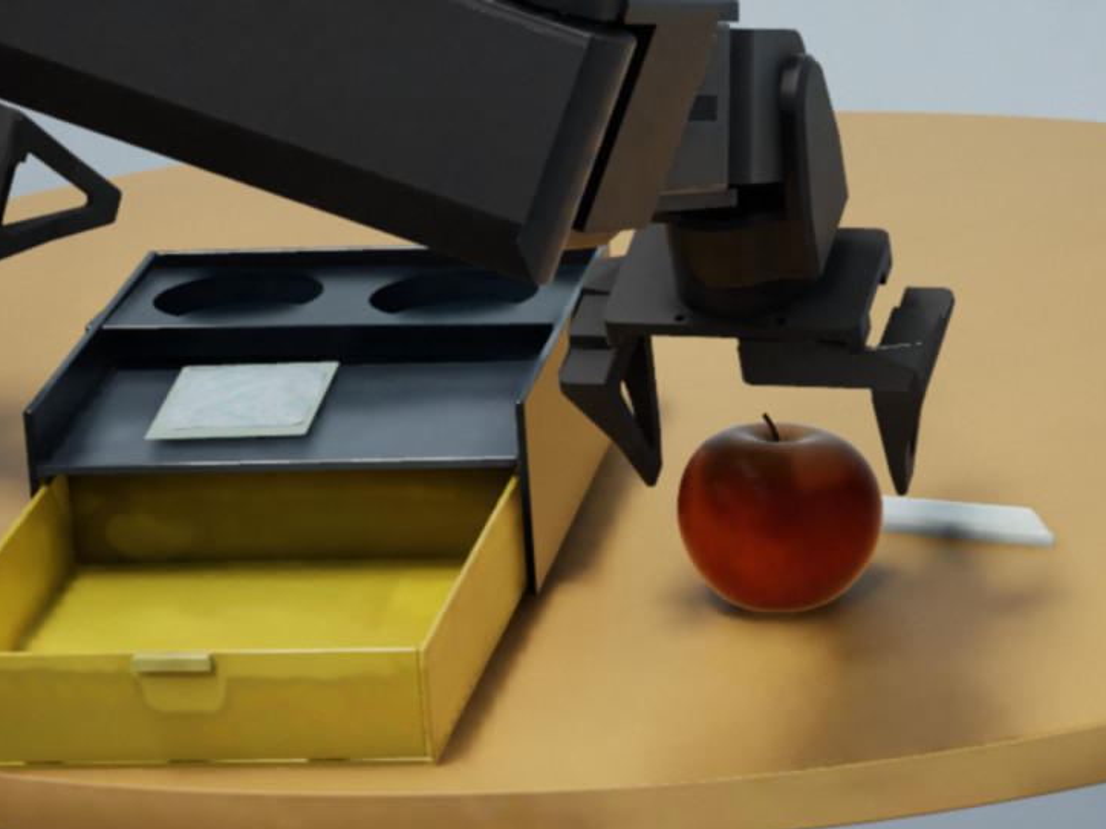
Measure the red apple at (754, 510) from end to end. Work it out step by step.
Actual size ~ 8.1 cm
Endpoints: (679, 490), (878, 543)
Apparent size = sqrt((878 - 679)**2 + (543 - 490)**2) = 206 px
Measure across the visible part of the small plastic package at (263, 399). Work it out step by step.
Actual size ~ 6.6 cm
Endpoints: (163, 403), (322, 398)
Apparent size = sqrt((322 - 163)**2 + (403 - 398)**2) = 159 px
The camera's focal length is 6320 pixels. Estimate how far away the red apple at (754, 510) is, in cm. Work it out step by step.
Depth = focal length * actual size / apparent size = 6320 * 8.1 / 206 = 248.5 cm
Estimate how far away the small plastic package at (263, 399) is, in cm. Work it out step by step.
Depth = focal length * actual size / apparent size = 6320 * 6.6 / 159 = 262.3 cm
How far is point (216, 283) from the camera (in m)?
2.742
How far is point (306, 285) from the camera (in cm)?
273.6
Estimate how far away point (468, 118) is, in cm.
203.9
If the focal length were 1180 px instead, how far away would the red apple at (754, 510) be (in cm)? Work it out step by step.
Depth = focal length * actual size / apparent size = 1180 * 8.1 / 206 = 46.4 cm
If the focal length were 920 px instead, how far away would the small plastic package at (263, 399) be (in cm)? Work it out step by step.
Depth = focal length * actual size / apparent size = 920 * 6.6 / 159 = 38.2 cm
